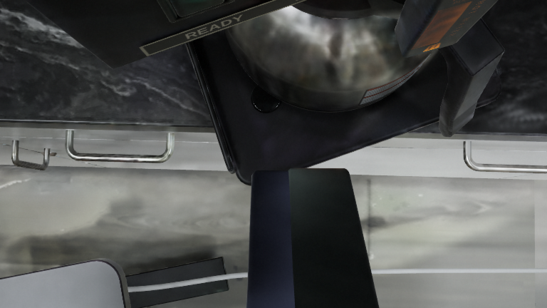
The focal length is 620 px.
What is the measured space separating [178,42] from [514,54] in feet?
1.342

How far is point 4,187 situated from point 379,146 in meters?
0.982

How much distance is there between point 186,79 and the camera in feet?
1.629

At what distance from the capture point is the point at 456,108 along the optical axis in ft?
1.225

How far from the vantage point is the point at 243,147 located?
18.63 inches

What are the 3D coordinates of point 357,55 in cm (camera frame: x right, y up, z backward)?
(5.0, 5.8, -36.5)

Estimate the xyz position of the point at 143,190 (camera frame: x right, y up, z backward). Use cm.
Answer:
(-28.5, -7.9, -135.6)

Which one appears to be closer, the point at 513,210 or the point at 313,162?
the point at 313,162

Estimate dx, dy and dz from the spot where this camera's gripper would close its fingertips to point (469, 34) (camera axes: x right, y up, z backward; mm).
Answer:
(95, 71, -233)

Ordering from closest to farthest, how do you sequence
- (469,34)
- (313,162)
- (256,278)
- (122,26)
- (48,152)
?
(256,278), (122,26), (469,34), (313,162), (48,152)

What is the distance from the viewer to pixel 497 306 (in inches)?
51.98

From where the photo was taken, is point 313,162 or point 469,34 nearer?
point 469,34

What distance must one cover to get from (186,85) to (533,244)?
107.3cm

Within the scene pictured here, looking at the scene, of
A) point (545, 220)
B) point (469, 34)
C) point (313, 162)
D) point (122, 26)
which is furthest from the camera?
point (545, 220)

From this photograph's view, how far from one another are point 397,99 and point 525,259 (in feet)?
3.278

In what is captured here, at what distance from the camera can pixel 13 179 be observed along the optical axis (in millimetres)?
1364

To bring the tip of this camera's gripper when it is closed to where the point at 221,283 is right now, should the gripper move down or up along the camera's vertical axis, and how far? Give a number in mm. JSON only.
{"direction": "down", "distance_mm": 250}

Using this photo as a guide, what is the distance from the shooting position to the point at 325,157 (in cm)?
47.1

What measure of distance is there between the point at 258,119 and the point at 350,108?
7.0cm

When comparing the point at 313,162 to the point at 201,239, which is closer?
the point at 313,162

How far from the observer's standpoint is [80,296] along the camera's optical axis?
0.465 meters

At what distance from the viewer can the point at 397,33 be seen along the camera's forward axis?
0.760ft

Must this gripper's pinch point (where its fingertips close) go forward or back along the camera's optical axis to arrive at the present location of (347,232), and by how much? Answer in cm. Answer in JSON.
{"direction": "back", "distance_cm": 1.8}

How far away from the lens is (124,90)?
1.630 feet

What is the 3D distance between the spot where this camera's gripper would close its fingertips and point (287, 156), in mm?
392

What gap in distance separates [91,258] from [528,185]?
37.86 inches

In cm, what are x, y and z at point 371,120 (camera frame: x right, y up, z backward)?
(7.5, 2.6, -47.3)
